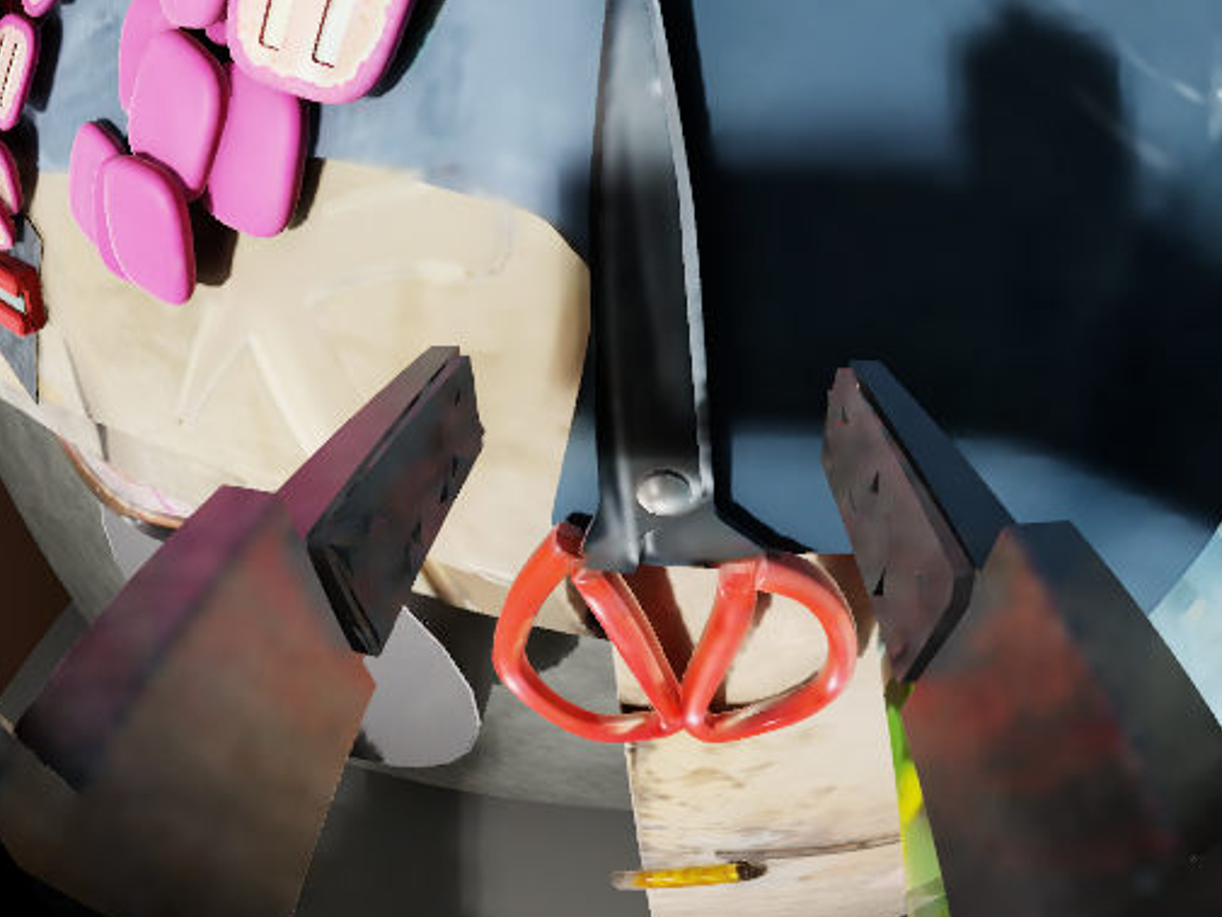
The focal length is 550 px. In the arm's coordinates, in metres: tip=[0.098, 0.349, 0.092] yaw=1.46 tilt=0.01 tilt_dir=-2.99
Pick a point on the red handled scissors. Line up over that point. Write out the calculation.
Red handled scissors: pixel (635, 521)
Spot straight below the gripper: (655, 360)
Error right in the image ≈ -0.003 m
Error up in the image ≈ -0.035 m
Image right, in the arm's axes = (cos(yaw), sin(yaw)) = (cos(1.46), sin(1.46)) = (0.111, 0.994)
Image up, in the arm's axes = (-sin(yaw), cos(yaw)) = (-0.994, 0.111)
Move = error right * image right + error up * image up = -0.003 * (0.111, 0.994) + (-0.035) * (-0.994, 0.111) = (0.034, -0.007) m
Target = tip + move = (0.098, 0.349) + (0.034, -0.007) = (0.132, 0.342) m
Length of the move = sqrt(0.034^2 + (-0.007)^2) = 0.035 m
Lined up already (within 0.02 m)? 0.035 >= 0.02, so no
